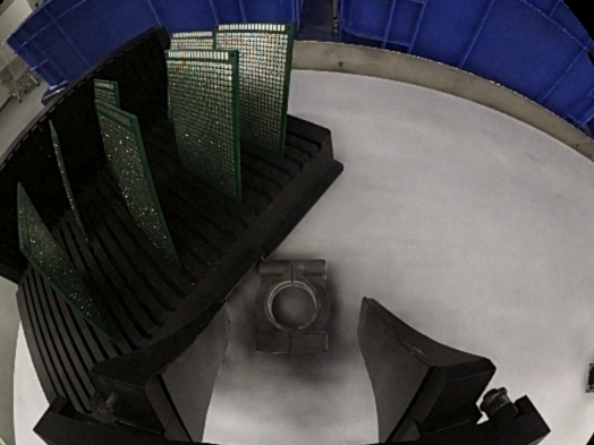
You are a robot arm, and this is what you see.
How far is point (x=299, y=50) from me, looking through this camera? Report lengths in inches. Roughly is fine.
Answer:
9
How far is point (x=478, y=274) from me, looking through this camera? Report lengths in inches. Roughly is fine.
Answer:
6
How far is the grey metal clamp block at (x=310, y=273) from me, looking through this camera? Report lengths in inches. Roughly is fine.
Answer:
5
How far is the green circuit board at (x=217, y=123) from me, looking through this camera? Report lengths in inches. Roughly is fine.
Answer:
4
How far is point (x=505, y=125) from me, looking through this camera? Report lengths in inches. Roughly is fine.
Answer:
9
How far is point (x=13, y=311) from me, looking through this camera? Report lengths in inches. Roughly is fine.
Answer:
30
